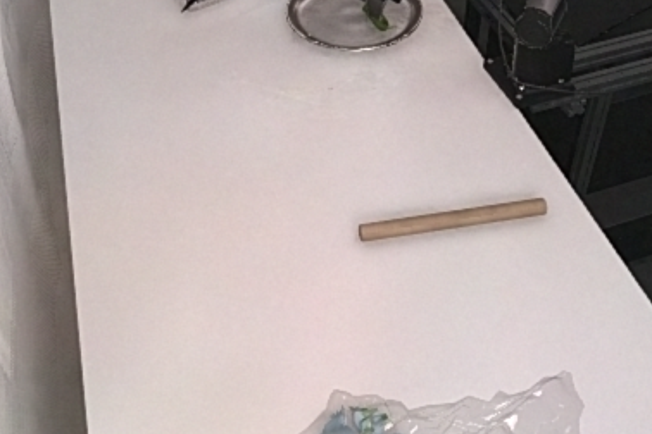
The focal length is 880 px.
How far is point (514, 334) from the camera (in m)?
1.157
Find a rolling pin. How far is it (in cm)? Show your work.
Pixel: (452, 217)
Edge pixels: (359, 233), (546, 205)
Size in the image = sqrt((546 - 359)^2 + (233 - 205)^2) = 189 px
Physical size ≈ 28.0 cm
Depth = focal length * physical size / size in the image = 880 * 28.0 / 189 = 130.4 cm
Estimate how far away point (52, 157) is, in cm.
206.3
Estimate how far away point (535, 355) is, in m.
1.133
